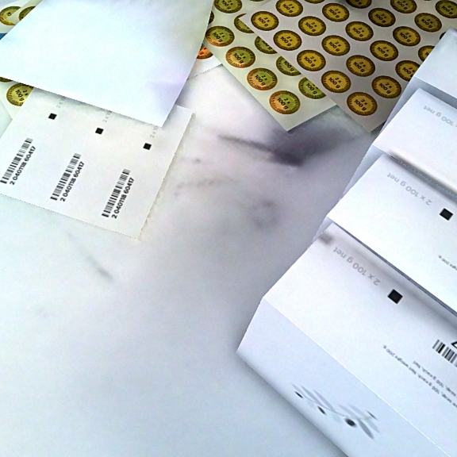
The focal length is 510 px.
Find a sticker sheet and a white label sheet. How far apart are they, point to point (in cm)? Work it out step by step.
Sticker sheet: pixel (252, 60), depth ≈ 37.3 cm
White label sheet: pixel (103, 151), depth ≈ 33.0 cm
Difference in the image plane ≈ 12.5 cm
Depth difference = 37.3 − 33.0 = 4.3 cm
Total distance = √(difference in the image plane² + depth difference²) = √(12.5² + 4.3²) = 13.2 cm
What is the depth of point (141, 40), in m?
0.374
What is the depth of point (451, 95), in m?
0.253
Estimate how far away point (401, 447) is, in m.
0.200
